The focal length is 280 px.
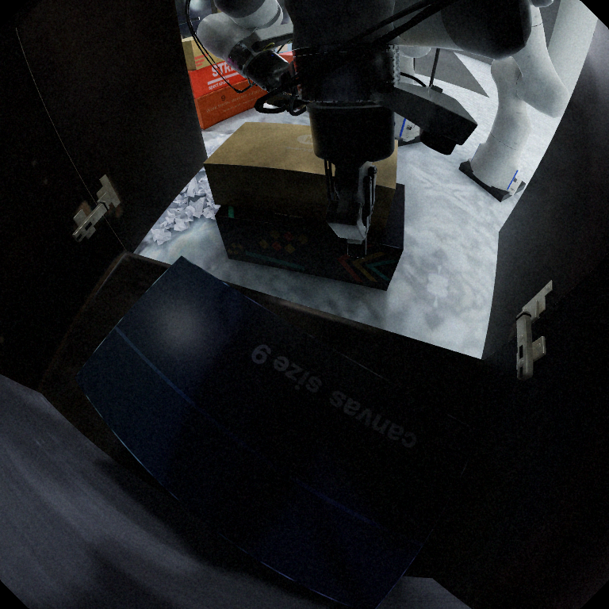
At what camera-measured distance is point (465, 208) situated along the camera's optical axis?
0.623 metres

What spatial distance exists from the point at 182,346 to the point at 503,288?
445mm

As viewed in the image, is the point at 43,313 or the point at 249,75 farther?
the point at 249,75

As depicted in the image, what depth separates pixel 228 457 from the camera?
170mm

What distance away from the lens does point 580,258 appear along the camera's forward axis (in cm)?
17.9

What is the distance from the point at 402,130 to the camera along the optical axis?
73.5cm

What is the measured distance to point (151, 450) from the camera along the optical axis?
0.553 ft

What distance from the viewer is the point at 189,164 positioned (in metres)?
0.543

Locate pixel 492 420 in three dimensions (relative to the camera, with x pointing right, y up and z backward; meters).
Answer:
(0.211, -0.131, -0.251)

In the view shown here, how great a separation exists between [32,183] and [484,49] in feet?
1.612

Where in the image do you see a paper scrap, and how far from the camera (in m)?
[179,220], 0.585 m

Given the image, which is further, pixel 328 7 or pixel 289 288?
pixel 289 288

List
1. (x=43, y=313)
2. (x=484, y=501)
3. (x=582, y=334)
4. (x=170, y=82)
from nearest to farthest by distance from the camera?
(x=582, y=334), (x=484, y=501), (x=43, y=313), (x=170, y=82)

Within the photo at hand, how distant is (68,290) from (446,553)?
1.995ft

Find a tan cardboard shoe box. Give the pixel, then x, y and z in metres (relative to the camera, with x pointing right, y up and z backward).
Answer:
[296,198], at (-0.012, 0.156, -0.398)

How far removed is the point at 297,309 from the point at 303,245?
5.12 inches

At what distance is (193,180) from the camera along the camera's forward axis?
63.7 centimetres

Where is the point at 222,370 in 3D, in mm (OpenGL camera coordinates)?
(-62, -50, -202)

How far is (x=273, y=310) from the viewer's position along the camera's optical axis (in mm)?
366

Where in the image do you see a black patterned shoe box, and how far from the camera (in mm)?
(370,269), 453 mm
